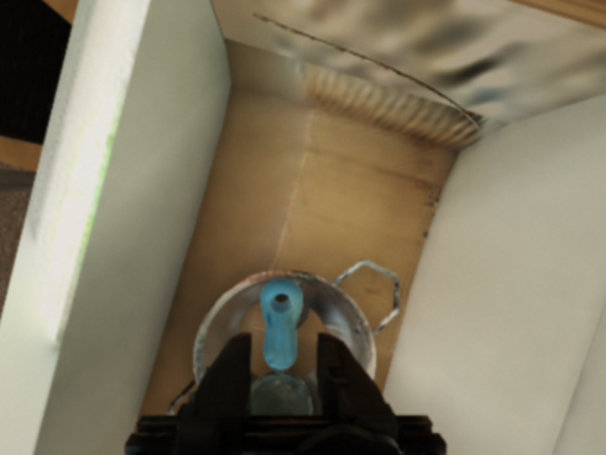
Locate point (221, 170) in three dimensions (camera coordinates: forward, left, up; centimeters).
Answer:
(15.3, 5.3, 3.8)

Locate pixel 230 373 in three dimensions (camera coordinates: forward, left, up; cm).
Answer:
(9.5, 2.7, -5.3)

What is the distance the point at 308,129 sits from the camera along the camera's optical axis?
0.154m

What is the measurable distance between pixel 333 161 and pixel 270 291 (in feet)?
0.293

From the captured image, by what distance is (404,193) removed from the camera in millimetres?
168

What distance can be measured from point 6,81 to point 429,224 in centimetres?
42.6

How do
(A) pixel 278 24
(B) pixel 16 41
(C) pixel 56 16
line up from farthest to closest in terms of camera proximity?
(C) pixel 56 16 → (B) pixel 16 41 → (A) pixel 278 24

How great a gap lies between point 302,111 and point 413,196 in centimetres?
9.0

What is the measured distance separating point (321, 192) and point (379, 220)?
0.139ft

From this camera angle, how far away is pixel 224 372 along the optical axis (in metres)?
0.095

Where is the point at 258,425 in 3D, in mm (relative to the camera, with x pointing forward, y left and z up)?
(87, 15, -64)

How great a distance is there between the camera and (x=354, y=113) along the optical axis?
14.7 centimetres

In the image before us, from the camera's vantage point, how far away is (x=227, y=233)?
15.9 centimetres

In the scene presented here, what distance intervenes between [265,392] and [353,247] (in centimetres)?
10.2

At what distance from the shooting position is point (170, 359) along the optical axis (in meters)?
0.159

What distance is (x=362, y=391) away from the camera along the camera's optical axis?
91mm

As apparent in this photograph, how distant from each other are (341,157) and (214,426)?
0.473ft

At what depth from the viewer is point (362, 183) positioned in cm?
16.4

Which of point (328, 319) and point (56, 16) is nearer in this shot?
point (328, 319)

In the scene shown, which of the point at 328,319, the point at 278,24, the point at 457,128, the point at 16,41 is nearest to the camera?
the point at 278,24

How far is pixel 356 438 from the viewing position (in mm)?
74

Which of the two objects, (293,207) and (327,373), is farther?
(293,207)

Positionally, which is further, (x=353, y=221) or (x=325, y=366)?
(x=353, y=221)
